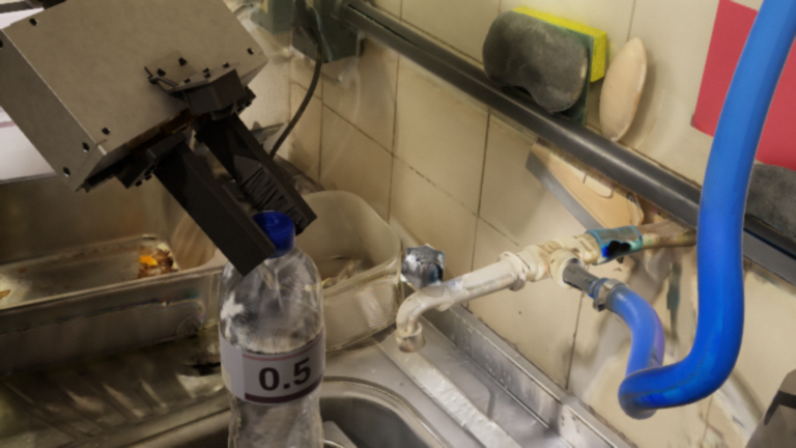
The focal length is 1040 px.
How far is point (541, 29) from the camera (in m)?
0.84
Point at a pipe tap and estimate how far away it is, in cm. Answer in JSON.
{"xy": [575, 253], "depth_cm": 76.0}
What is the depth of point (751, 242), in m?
0.71
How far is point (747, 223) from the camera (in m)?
0.72
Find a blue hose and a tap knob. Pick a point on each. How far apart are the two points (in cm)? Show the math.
Blue hose: pixel (769, 44), depth ≈ 48.2 cm
Tap knob: pixel (424, 271), depth ≈ 69.9 cm
Difference in the image plane ≈ 19.3 cm
Depth difference = 69.9 − 48.2 = 21.7 cm
Total distance = √(difference in the image plane² + depth difference²) = √(19.3² + 21.7²) = 29.0 cm
